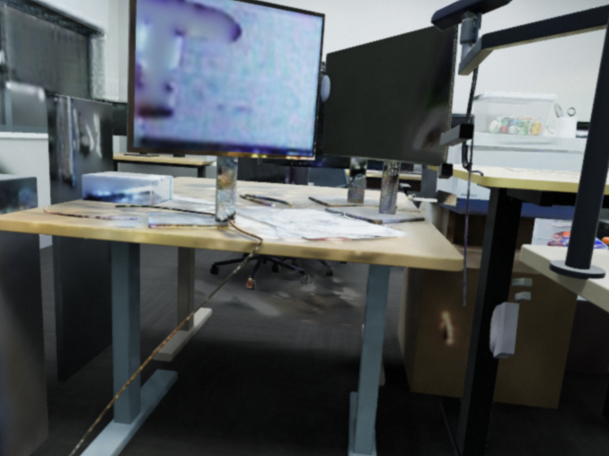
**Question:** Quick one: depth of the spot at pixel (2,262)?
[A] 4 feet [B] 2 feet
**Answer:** A

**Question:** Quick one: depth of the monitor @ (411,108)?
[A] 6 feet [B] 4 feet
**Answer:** B

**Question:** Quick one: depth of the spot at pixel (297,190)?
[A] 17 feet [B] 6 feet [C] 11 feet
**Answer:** B

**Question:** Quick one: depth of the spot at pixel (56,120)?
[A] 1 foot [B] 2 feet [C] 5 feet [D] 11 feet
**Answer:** C

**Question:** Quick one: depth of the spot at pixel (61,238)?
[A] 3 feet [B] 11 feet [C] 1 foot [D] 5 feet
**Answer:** D

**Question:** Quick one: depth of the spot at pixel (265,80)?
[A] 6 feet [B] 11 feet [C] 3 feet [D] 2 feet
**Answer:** C

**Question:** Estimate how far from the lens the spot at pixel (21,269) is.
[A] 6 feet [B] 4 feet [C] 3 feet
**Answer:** B

